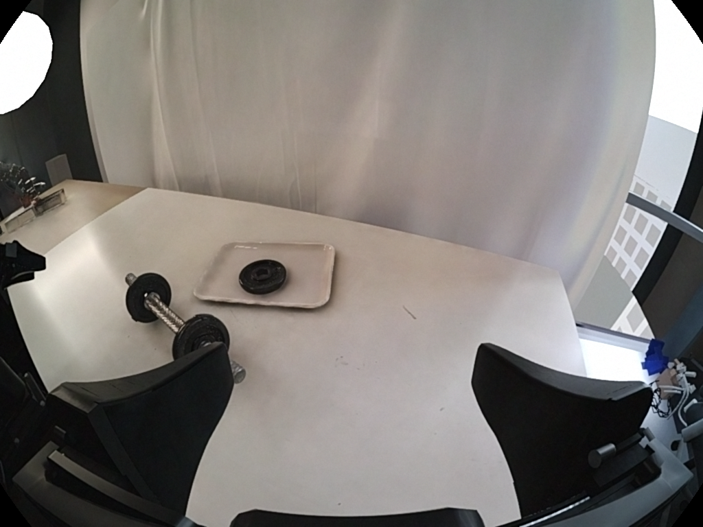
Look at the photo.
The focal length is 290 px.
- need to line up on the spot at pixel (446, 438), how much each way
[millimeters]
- Right 118 millimeters, down 212 millimeters.
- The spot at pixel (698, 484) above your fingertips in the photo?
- No.
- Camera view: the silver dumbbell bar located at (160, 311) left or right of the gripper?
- Left.
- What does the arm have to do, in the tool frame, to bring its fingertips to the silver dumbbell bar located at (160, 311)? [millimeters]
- Left 300 millimeters, down 86 millimeters, forward 257 millimeters.
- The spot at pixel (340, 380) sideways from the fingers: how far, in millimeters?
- Left 15 millimeters.
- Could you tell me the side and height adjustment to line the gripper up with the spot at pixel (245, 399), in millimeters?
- Left 143 millimeters, down 184 millimeters.
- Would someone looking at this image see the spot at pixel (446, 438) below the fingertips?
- Yes.
